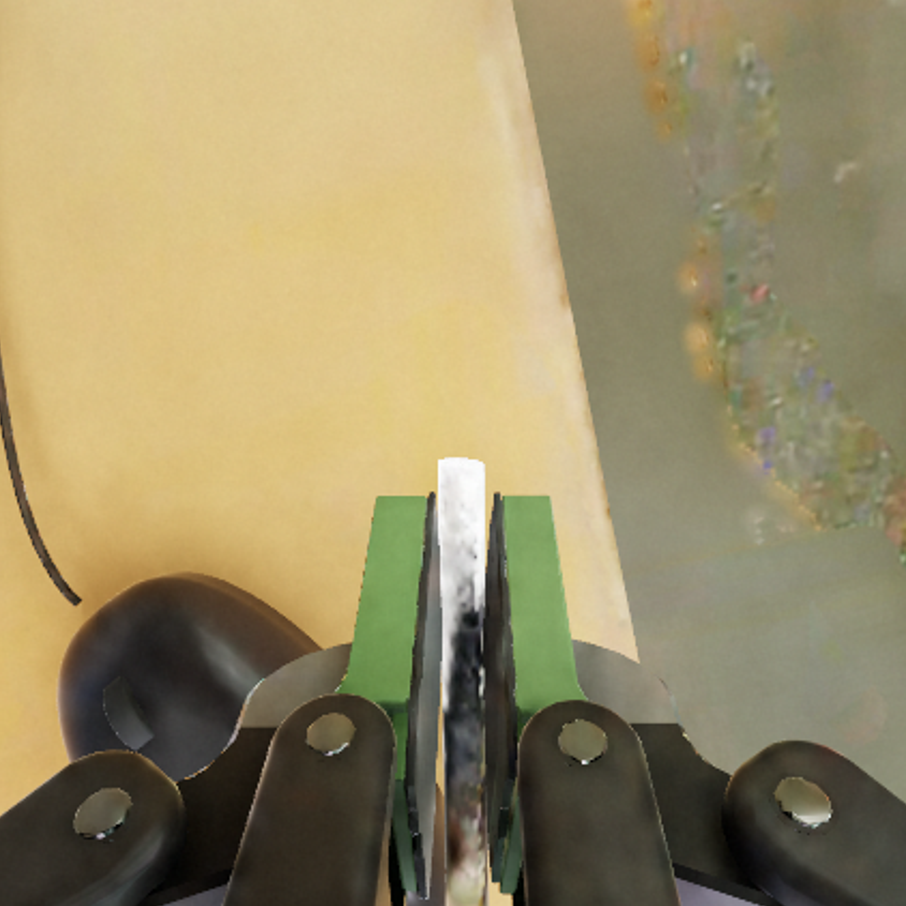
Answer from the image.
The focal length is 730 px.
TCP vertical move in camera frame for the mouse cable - down
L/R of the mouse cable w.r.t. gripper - left
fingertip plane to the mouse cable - 3.9 cm
